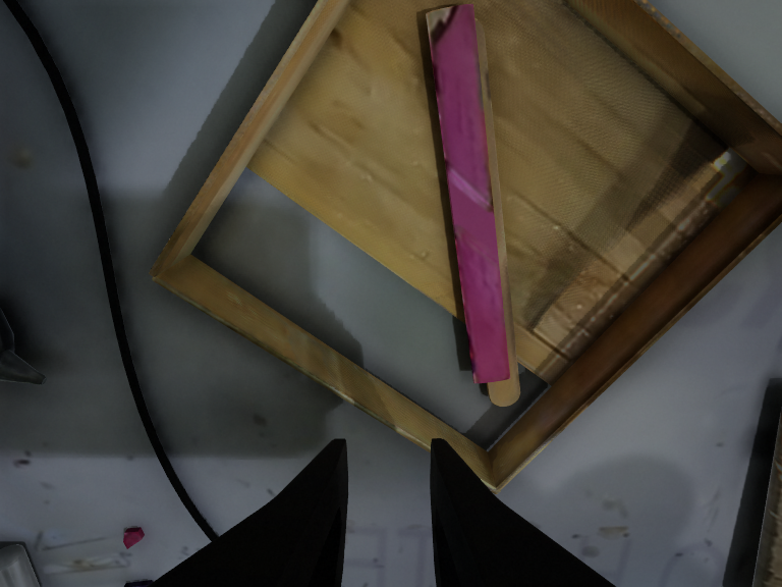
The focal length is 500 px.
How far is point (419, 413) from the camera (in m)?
0.147
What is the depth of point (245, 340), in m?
0.146
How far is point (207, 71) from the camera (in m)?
0.120
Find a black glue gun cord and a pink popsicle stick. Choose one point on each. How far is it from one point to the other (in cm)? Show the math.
Black glue gun cord: pixel (66, 99), depth ≈ 12.1 cm
Pink popsicle stick: pixel (455, 48), depth ≈ 11.1 cm
Difference in the image plane ≈ 9.3 cm
Depth difference = 12.1 - 11.1 = 1.0 cm
Total distance = √(difference in the image plane² + depth difference²) = √(9.3² + 1.0²) = 9.4 cm
